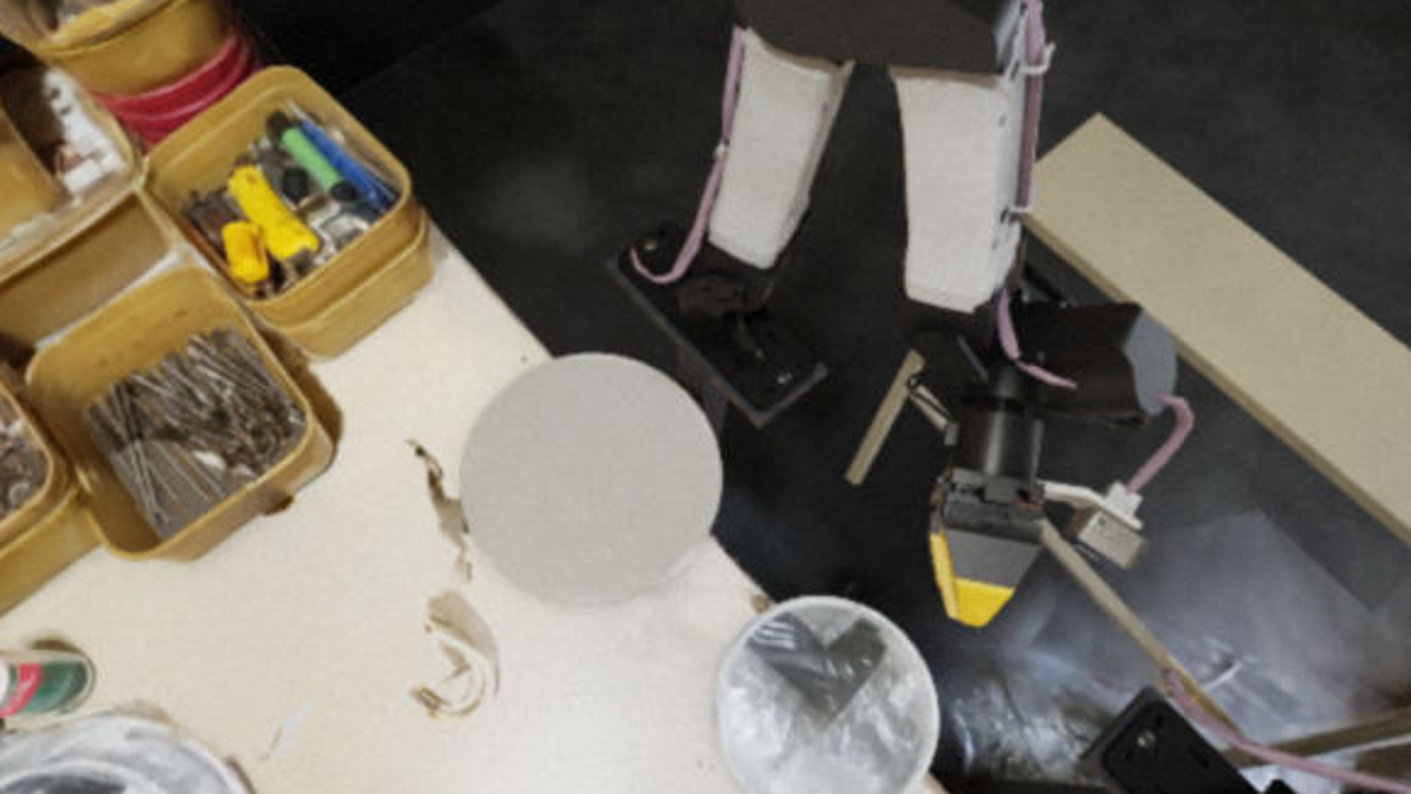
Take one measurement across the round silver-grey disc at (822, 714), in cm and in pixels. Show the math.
Physical size: about 16.5 cm
Endpoints: (727, 762), (924, 664)
Size in pixels = sqrt((924 - 727)^2 + (762 - 664)^2) = 220 px
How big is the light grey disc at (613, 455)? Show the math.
Physical size: about 21.0 cm
Endpoints: (498, 571), (680, 388)
Size in pixels = sqrt((680 - 498)^2 + (571 - 388)^2) = 258 px
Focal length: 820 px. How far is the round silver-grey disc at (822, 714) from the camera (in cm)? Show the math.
Depth = focal length * physical size / size in pixels = 820 * 16.5 / 220 = 61.5 cm
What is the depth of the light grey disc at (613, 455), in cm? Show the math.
Depth = focal length * physical size / size in pixels = 820 * 21.0 / 258 = 66.7 cm
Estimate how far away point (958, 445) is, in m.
0.57
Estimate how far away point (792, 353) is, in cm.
71.1
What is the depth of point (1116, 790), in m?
0.60
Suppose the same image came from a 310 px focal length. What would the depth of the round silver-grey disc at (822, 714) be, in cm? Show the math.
Depth = focal length * physical size / size in pixels = 310 * 16.5 / 220 = 23.2 cm
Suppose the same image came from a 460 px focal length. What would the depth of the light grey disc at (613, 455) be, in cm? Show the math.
Depth = focal length * physical size / size in pixels = 460 * 21.0 / 258 = 37.4 cm
